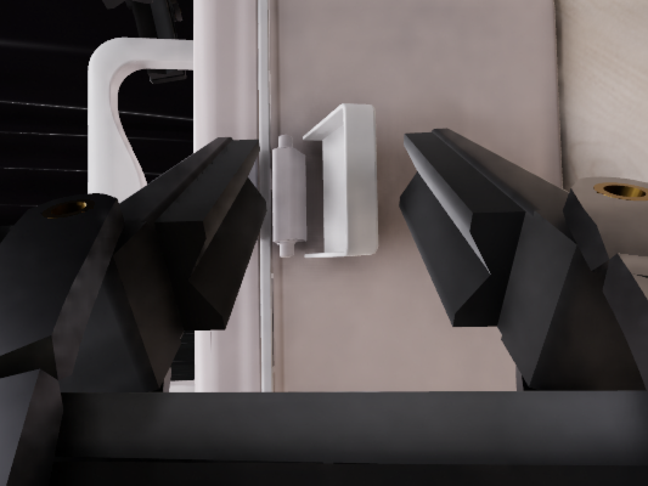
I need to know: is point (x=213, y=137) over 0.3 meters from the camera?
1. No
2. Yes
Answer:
1.
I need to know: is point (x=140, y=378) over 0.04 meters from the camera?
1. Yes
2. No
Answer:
1.
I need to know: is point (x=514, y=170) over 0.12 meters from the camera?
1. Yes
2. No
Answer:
2.
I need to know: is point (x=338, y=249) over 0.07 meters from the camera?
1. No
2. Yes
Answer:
2.
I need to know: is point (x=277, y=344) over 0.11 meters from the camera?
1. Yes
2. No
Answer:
1.
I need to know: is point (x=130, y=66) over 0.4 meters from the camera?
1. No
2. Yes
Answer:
1.
